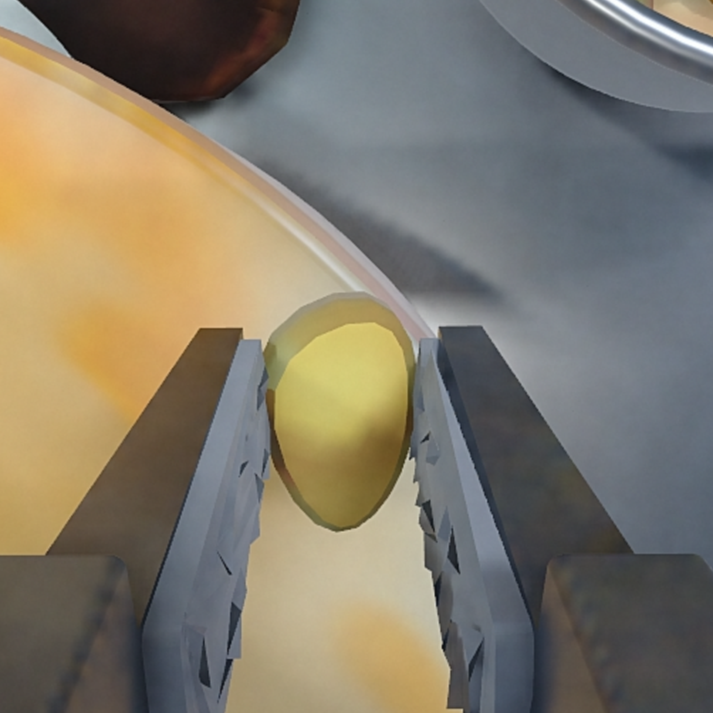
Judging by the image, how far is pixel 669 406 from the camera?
0.630ft

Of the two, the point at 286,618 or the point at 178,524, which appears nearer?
the point at 178,524

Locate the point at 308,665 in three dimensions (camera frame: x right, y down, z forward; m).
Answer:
(-0.009, 0.058, 0.129)

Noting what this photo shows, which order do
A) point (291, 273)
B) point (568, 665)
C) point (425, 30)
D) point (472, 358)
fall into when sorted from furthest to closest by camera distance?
point (425, 30) → point (291, 273) → point (472, 358) → point (568, 665)

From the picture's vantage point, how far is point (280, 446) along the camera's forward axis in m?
0.07

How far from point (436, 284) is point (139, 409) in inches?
3.77

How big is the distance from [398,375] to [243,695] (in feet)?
0.30

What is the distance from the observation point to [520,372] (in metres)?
0.19

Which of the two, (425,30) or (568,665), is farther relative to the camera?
(425,30)

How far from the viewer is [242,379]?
0.06 m

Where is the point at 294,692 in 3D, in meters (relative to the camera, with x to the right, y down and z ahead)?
(-0.012, 0.063, 0.131)

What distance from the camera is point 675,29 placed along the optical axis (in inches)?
3.84

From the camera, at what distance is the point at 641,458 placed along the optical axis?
0.641ft

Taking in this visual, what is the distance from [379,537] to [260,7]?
0.417 ft

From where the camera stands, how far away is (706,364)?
189 mm

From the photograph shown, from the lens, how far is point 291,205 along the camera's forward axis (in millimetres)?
118

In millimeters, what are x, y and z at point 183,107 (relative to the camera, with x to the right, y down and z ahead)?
(-47, -68, 188)

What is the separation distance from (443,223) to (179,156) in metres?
0.09

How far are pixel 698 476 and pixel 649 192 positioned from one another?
7.9 centimetres

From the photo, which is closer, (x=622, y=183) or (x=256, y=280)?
(x=256, y=280)

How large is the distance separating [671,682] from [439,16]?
0.18 m

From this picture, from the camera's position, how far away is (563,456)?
0.160ft

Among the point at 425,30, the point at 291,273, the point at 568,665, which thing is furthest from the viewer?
the point at 425,30
